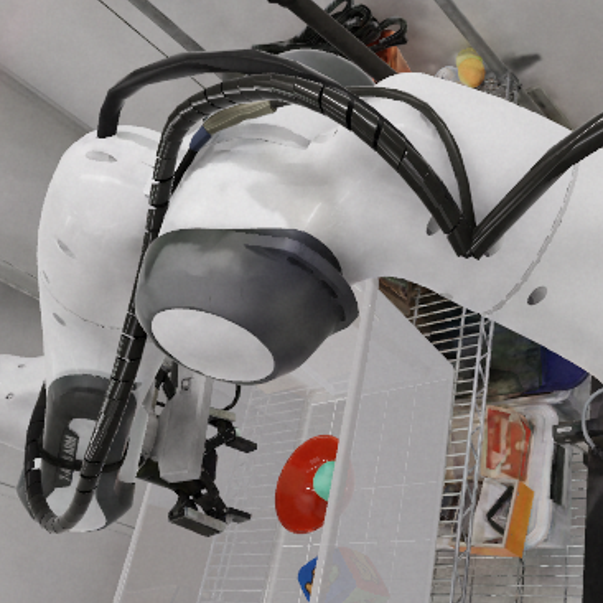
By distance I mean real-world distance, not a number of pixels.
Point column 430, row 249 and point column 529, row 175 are 0.070m apart.
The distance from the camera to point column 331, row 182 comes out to 0.400m.
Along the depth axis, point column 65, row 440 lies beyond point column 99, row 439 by 0.143m.
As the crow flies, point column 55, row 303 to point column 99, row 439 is 0.118m.
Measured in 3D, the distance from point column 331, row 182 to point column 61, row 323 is 0.258m.
